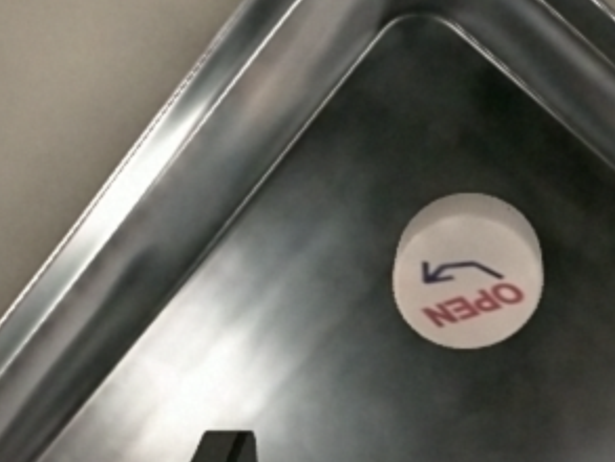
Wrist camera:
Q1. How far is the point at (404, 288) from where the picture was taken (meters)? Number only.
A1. 0.213

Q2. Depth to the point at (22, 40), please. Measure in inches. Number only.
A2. 8.7

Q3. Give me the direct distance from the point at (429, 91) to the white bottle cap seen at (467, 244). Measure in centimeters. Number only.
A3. 3.3

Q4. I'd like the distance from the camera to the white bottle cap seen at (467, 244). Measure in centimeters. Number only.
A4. 20.7

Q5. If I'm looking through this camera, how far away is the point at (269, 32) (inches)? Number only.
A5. 7.4

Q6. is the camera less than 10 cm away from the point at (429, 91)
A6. nope

